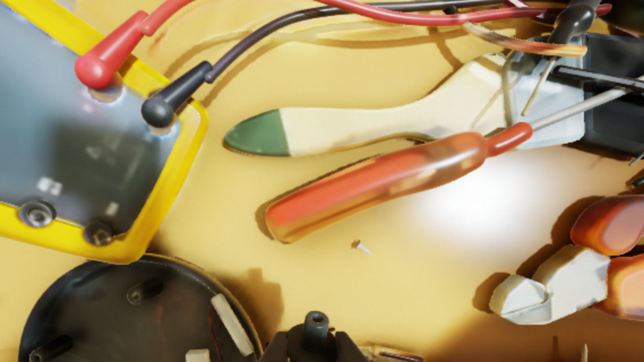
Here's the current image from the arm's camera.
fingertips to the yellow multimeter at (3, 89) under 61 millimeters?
no
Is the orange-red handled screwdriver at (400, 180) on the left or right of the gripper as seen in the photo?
right
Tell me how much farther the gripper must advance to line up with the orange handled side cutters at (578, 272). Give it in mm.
29 millimeters
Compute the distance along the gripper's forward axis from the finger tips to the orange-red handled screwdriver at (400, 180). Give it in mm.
36 millimeters
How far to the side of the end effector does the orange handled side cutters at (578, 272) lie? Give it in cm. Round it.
11 centimeters right
